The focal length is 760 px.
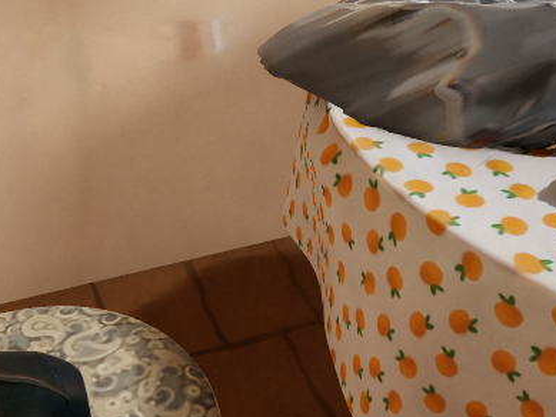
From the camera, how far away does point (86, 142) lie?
1.450 meters

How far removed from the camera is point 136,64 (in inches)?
55.16

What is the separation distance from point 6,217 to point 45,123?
0.215 meters

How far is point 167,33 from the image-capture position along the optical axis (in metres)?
1.390

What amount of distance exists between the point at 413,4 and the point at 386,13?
2.1 centimetres

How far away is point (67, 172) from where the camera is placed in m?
1.471

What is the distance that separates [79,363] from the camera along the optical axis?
2.671 ft

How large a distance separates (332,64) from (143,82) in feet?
2.934

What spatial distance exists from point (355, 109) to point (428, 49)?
0.239 feet

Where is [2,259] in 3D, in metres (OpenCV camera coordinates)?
(-0.555, 0.101, 1.523)

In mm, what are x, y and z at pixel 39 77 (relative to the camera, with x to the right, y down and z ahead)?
(-429, -235, 1346)

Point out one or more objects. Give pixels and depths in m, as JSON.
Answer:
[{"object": "grey plastic bag", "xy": [395, 39], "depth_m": 0.550}]

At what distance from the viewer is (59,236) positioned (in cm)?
154.3

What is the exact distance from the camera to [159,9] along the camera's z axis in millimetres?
1358

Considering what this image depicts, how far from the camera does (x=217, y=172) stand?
160.0cm
